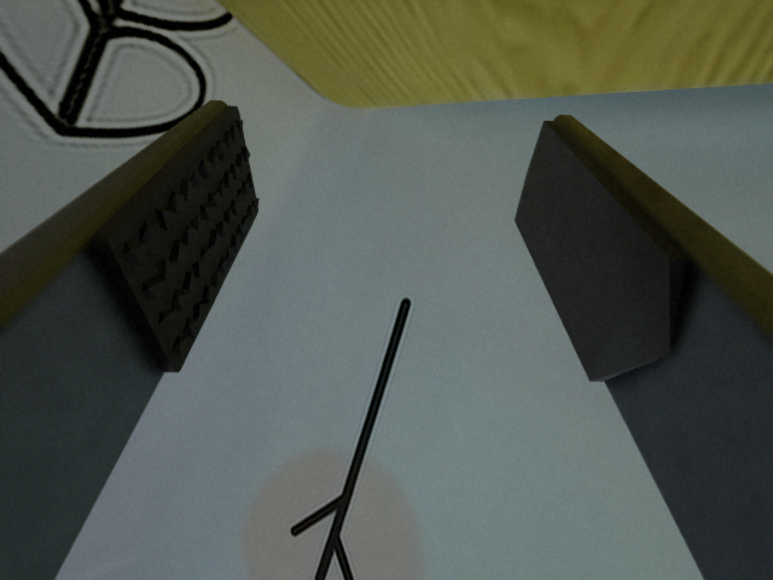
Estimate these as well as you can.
To grasp the spot at pixel 411,97, the jaws have to slide right.
Measured along the approach axis, the fingertips are short of the spot at pixel 687,85 by 3.2 in.
For the fingers to line up with the spot at pixel 606,1, the hand should shift 2.8 in right.
The along-axis distance from the fingertips to the spot at pixel 411,97 works out to 6.0 in.
